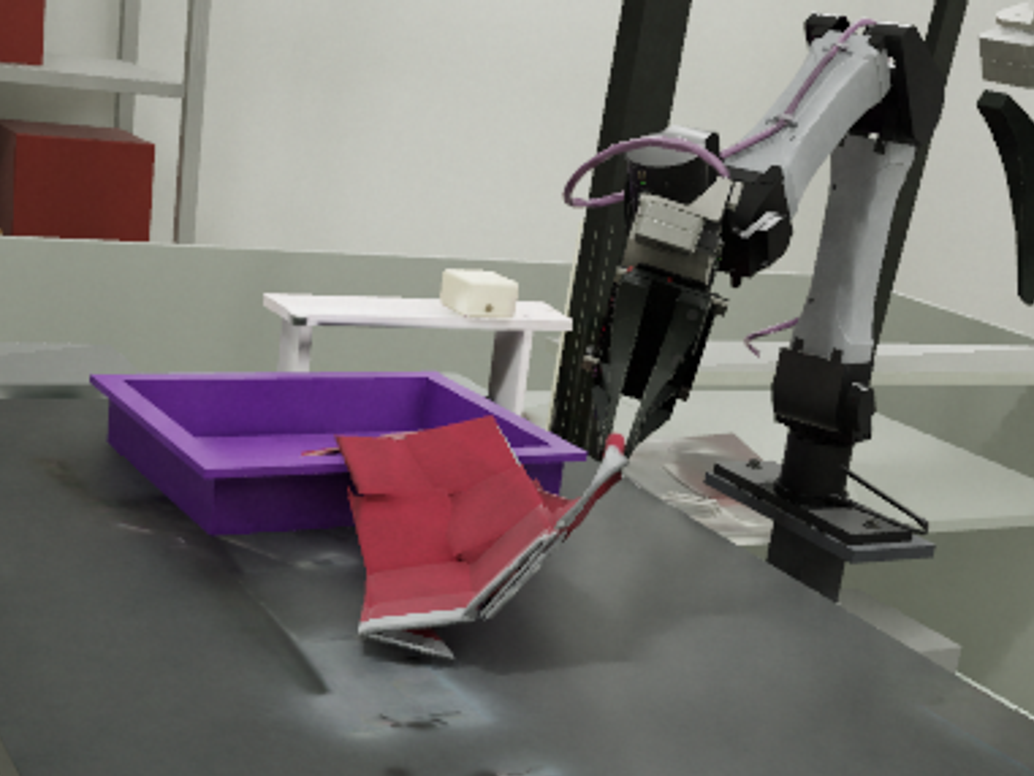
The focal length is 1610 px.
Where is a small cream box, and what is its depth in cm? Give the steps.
Location: (479, 297)
Edge pixels: (442, 291), (518, 297)
Apparent span = √((518 − 442)² + (297 − 291)²) = 76 px
Actual span ≈ 8.1 cm
Depth = focal length × actual span ÷ apparent span = 1610 × 8.1 ÷ 76 = 171.6 cm
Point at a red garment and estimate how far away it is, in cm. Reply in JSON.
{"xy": [422, 573], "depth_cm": 119.2}
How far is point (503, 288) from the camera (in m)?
1.682
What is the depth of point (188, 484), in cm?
129.0
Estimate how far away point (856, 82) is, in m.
1.303
